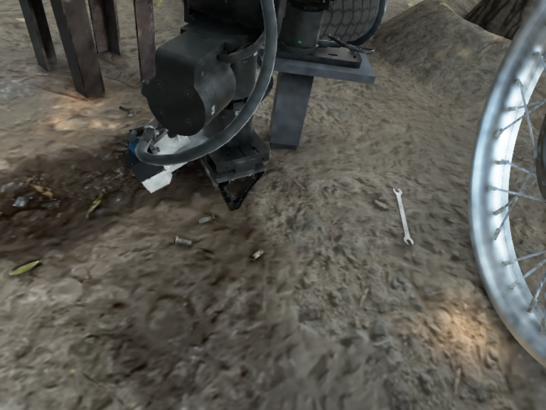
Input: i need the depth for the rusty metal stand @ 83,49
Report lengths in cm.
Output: about 67.1 cm
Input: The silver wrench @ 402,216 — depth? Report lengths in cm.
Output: about 62.2 cm
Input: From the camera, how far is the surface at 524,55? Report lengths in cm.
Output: about 56.7 cm
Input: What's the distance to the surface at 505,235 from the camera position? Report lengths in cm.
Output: about 59.1 cm
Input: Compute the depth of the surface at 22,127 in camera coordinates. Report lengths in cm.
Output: about 65.2 cm
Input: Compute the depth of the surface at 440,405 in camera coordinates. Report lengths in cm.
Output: about 41.5 cm
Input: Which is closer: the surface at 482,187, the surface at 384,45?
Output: the surface at 482,187
